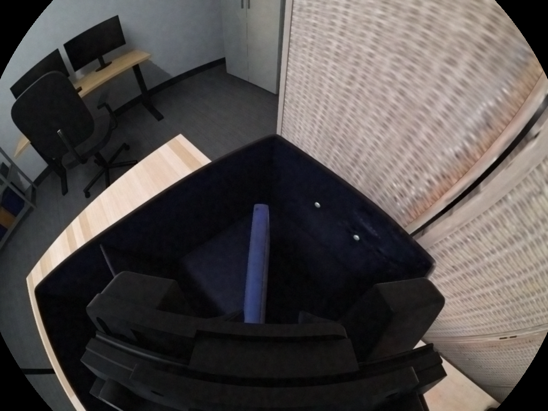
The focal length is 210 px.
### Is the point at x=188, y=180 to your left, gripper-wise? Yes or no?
yes

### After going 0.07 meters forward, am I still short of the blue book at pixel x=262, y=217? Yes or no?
yes

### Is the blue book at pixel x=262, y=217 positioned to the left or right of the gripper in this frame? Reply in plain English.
To line up with the blue book at pixel x=262, y=217, the gripper must shift left.

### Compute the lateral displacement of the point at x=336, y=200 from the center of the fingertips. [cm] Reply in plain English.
The left-right offset of the point at x=336, y=200 with respect to the end effector is 8.8 centimeters right.

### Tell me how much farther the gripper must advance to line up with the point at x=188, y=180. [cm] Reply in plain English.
The along-axis distance from the fingertips to the point at x=188, y=180 works out to 14.3 centimeters.

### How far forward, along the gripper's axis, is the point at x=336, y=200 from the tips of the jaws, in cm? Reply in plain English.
To be level with the point at x=336, y=200, the gripper must still advance 16.3 centimeters.

